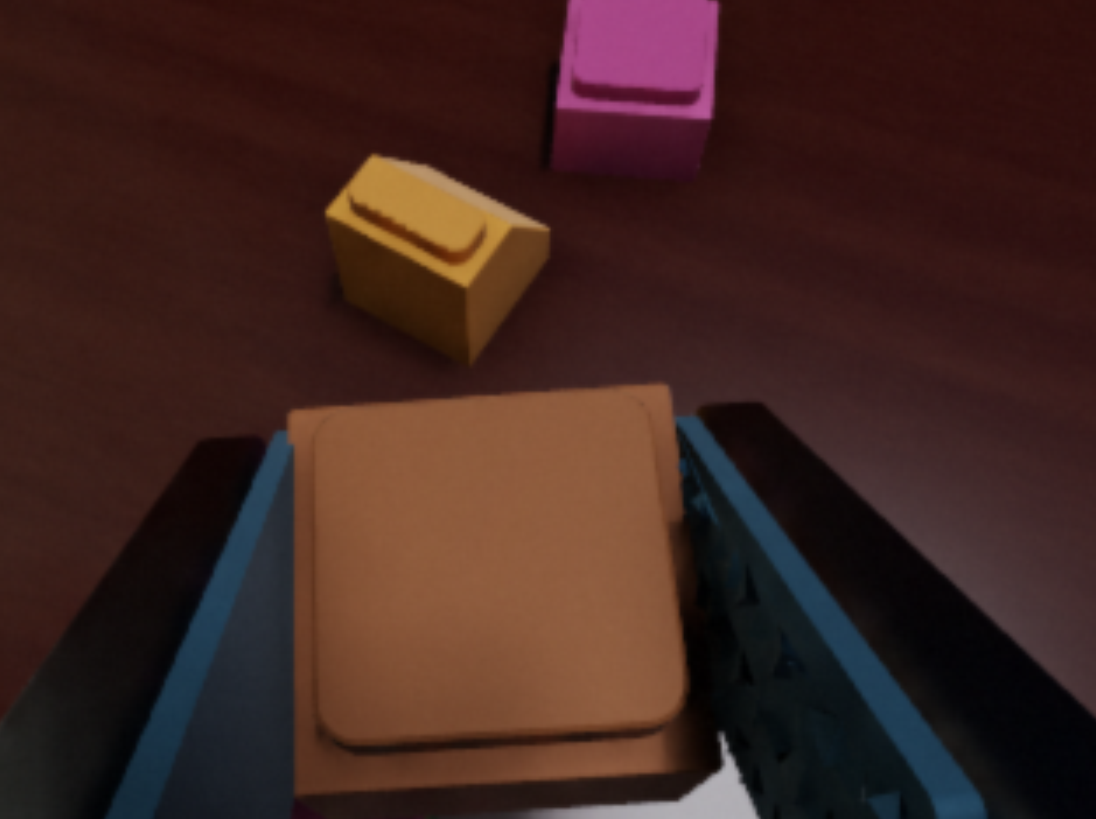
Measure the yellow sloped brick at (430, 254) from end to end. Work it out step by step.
Actual span ≈ 4.3 cm
Edges: (332, 201), (514, 301)
Span in the image = sqrt((514 - 332)^2 + (301 - 201)^2) = 208 px
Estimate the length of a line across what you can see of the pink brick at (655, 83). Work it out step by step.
Actual span ≈ 3.2 cm
Edges: (560, 75), (714, 88)
Span in the image = sqrt((714 - 560)^2 + (88 - 75)^2) = 155 px
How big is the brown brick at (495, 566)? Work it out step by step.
Actual span ≈ 3.3 cm
Edges: (485, 395), (511, 811)
Span in the image = sqrt((511 - 485)^2 + (811 - 395)^2) = 417 px
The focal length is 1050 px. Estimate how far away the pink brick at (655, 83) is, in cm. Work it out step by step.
Distance from the camera = focal length * actual span / span in the image = 1050 * 3.2 / 155 = 21.7 cm
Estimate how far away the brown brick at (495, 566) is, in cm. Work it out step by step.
Distance from the camera = focal length * actual span / span in the image = 1050 * 3.3 / 417 = 8.3 cm
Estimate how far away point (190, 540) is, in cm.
7.0
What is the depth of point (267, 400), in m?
0.216
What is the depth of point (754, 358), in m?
0.215
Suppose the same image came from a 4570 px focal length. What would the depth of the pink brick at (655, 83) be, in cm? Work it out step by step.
Distance from the camera = focal length * actual span / span in the image = 4570 * 3.2 / 155 = 94.3 cm
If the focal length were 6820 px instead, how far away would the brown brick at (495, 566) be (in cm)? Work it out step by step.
Distance from the camera = focal length * actual span / span in the image = 6820 * 3.3 / 417 = 54.0 cm
